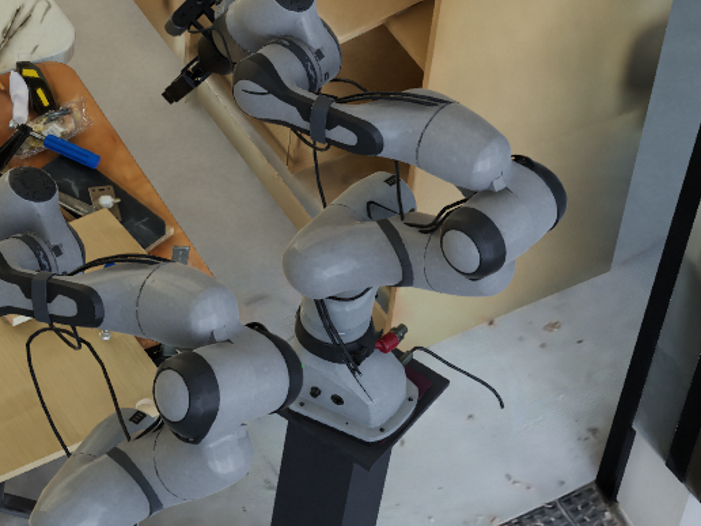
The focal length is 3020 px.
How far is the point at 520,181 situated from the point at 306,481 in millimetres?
846

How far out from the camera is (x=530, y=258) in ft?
19.465

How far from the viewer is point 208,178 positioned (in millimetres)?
6198

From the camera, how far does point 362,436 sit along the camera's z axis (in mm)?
4739

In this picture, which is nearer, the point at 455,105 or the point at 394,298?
the point at 455,105

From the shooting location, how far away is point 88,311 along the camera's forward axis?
13.258 ft

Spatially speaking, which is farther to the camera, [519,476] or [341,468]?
[519,476]

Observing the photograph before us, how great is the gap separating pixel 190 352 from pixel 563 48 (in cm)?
174.1

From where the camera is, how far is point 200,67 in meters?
4.566

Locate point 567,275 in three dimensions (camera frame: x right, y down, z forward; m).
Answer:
(0.434, 0.025, 6.053)

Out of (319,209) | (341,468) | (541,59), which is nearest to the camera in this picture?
(341,468)

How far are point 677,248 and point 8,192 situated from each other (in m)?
1.455

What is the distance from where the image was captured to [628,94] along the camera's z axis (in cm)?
571.0

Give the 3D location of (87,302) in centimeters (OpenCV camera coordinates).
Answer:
(-35.0, 5.2, 403.7)

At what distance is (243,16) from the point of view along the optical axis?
4.429 meters

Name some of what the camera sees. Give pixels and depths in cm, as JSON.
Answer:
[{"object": "yellow black utility knife", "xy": [48, 103], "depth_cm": 515.4}]

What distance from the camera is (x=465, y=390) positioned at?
588.6cm

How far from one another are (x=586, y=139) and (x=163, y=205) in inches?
40.52
